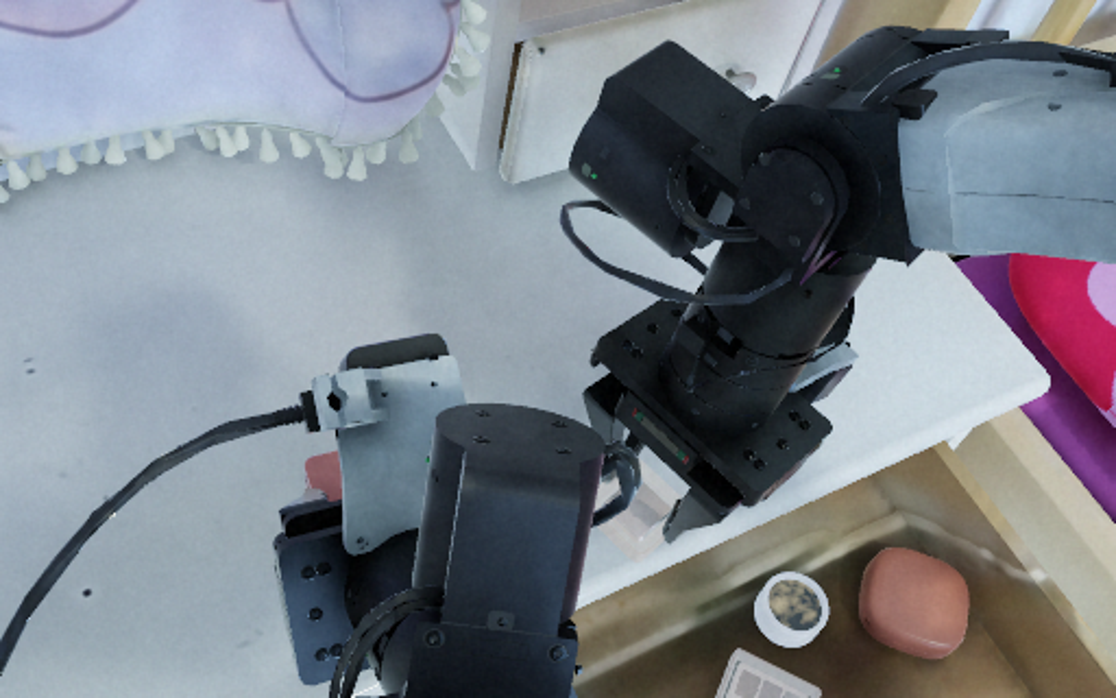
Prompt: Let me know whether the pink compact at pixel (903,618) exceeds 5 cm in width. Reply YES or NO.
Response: YES

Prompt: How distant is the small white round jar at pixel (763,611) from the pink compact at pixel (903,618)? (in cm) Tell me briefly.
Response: I get 9.3 cm.

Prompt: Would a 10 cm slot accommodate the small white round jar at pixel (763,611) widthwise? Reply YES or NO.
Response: YES

